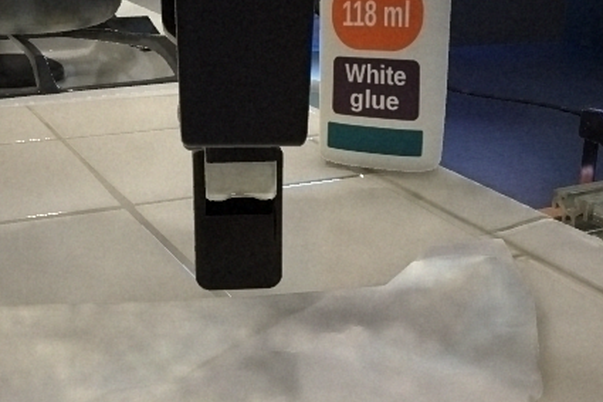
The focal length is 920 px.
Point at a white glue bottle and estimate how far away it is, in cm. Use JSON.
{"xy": [365, 23], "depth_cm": 39.8}
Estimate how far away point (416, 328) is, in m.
0.25
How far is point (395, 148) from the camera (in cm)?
41.5
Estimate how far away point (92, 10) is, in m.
0.63
